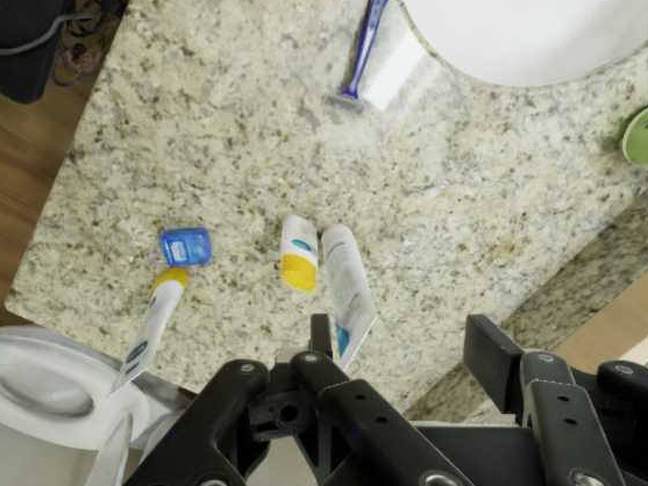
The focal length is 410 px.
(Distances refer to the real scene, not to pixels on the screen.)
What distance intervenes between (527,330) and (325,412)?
0.486 m

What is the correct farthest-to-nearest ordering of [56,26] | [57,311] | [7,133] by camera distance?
[7,133] → [57,311] → [56,26]

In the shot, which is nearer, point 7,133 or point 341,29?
point 341,29

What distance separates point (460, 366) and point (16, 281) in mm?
581

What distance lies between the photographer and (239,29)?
378 mm

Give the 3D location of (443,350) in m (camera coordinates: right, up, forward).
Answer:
(0.163, -0.148, 0.564)

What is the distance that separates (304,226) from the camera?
44.5cm

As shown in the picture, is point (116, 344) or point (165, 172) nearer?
point (165, 172)

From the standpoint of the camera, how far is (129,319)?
51.0cm

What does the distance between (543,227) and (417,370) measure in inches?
9.87

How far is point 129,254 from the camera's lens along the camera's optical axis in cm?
47.0

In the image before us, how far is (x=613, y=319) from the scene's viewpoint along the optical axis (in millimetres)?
429

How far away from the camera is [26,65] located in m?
0.479

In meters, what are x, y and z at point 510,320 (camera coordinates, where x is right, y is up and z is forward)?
(0.241, -0.101, 0.540)

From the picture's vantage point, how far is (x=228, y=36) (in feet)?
1.246

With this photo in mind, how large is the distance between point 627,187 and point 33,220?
61.32 inches

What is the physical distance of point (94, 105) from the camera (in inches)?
15.63

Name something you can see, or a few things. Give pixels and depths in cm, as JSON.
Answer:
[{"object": "white bottle", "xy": [293, 226], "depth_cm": 43.4}, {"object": "blue small container", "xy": [172, 245], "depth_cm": 44.9}, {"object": "white tube", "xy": [132, 362], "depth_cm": 36.8}]
